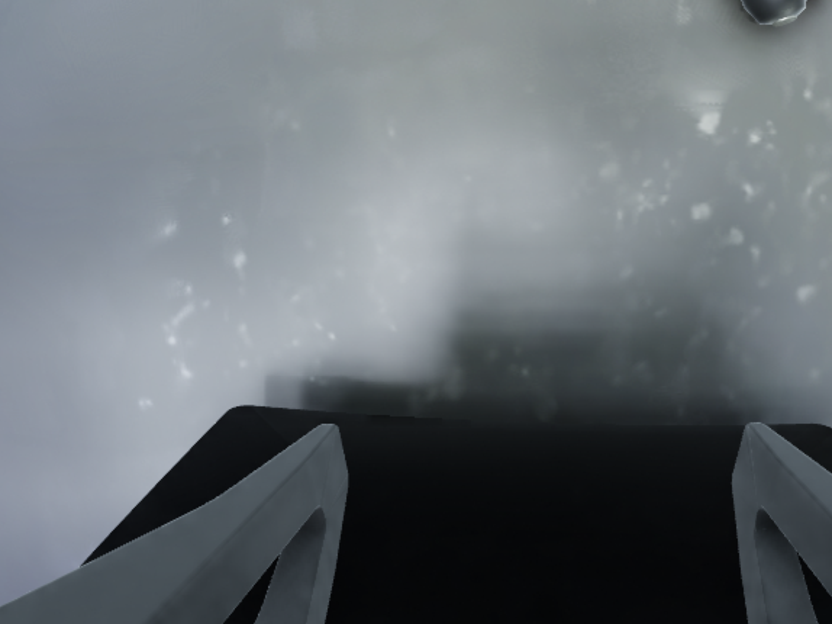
The spot at (426, 437) and the spot at (560, 565), which one is more close to the robot fingers?
=> the spot at (560, 565)
How far ahead, along the approach direction, is the spot at (544, 475) from the gripper fingers?
=> about 6.0 cm
how far left-right is the spot at (544, 475) relative to the hand
=> right by 0.2 cm
